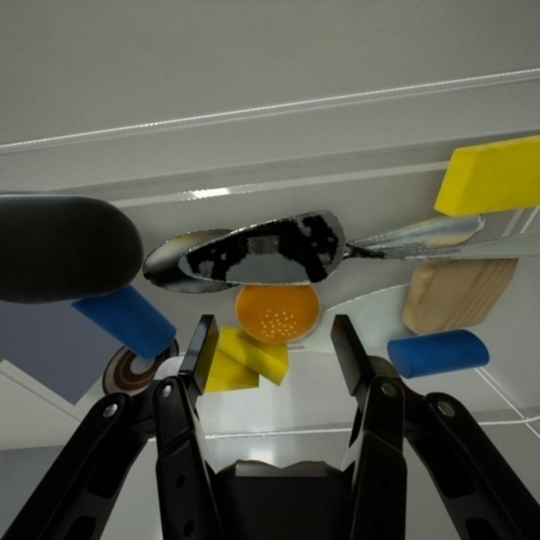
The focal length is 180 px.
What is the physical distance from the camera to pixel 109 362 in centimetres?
13.5

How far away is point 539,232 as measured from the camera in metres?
0.09

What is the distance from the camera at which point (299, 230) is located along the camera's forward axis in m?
0.09

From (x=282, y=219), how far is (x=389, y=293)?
0.10 meters

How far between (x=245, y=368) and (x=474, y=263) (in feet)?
0.58

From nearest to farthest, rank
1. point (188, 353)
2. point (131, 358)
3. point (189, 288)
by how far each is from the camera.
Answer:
point (188, 353) < point (189, 288) < point (131, 358)

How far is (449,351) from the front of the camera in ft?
0.44

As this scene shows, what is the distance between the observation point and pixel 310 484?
54 mm

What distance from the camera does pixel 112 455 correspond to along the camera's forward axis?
7.3cm

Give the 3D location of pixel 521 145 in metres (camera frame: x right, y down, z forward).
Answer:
(0.102, -0.051, 0.074)

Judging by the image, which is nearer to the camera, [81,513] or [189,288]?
[81,513]

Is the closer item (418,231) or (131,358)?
(418,231)

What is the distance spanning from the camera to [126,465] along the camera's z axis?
0.07 m

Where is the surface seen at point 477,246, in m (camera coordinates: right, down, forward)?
(0.102, -0.012, 0.090)

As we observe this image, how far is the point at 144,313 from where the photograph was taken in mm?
121

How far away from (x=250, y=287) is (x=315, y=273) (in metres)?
0.04

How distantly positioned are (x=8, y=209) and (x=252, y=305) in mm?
109
